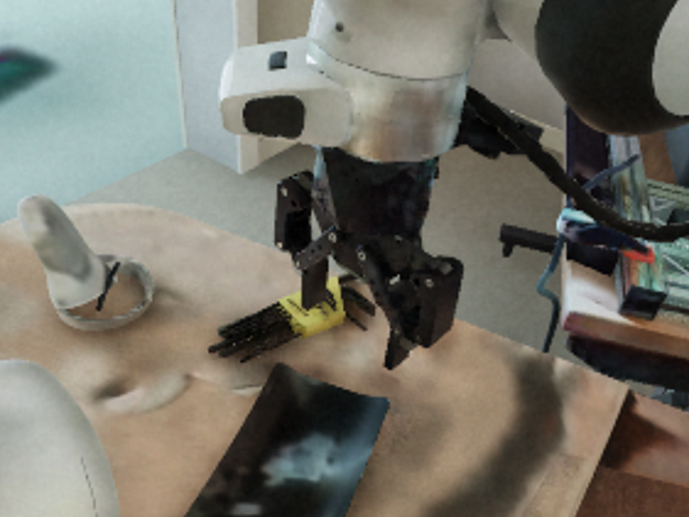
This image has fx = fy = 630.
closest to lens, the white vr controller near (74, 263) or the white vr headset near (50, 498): the white vr headset
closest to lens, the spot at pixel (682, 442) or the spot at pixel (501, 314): the spot at pixel (682, 442)
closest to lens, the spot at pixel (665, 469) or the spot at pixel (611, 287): the spot at pixel (665, 469)
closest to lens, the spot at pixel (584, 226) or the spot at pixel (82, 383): the spot at pixel (82, 383)
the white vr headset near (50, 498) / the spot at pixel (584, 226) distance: 53.2 centimeters
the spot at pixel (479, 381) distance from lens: 58.4 centimeters
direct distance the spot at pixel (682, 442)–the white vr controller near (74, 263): 56.7 centimeters
